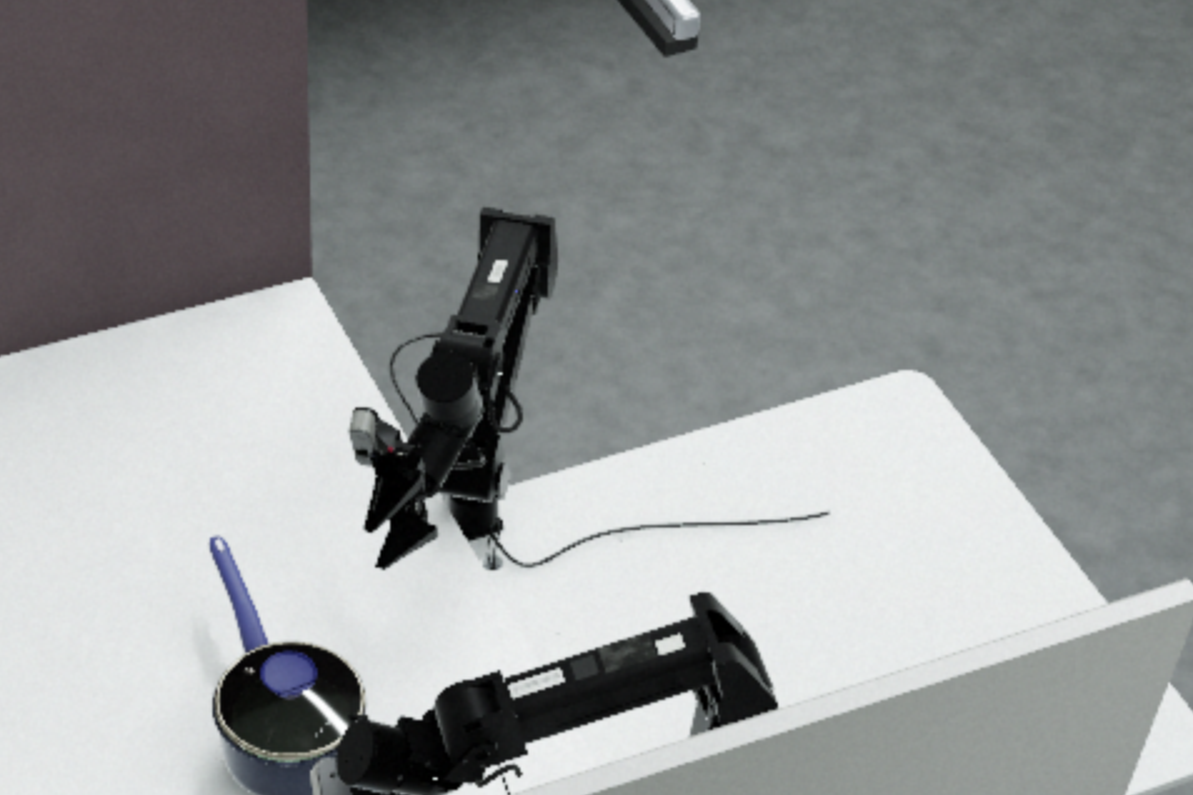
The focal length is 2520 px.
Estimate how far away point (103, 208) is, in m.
3.00
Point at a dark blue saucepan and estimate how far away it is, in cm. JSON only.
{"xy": [283, 776], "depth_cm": 263.3}
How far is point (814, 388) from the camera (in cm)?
420.1
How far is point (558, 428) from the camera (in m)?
4.13
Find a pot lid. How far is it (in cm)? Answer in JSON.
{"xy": [283, 693], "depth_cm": 261.4}
